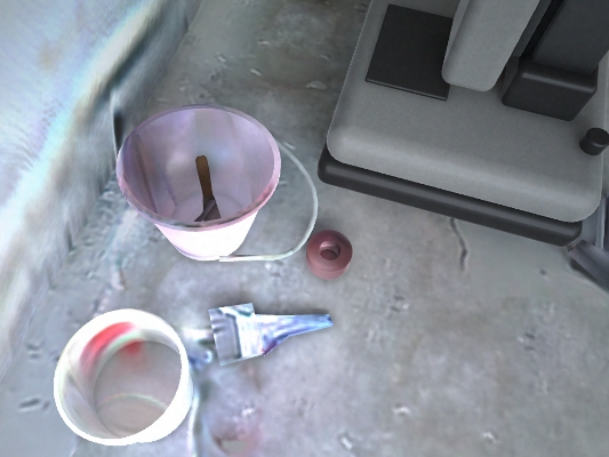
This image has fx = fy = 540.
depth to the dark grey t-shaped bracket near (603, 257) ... 40.9 inches
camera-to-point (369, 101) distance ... 37.7 inches
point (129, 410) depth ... 33.9 inches
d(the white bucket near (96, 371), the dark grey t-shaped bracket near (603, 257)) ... 36.8 inches
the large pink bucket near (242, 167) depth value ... 40.2 inches
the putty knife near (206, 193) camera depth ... 40.2 inches
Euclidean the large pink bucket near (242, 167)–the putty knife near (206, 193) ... 3.4 inches
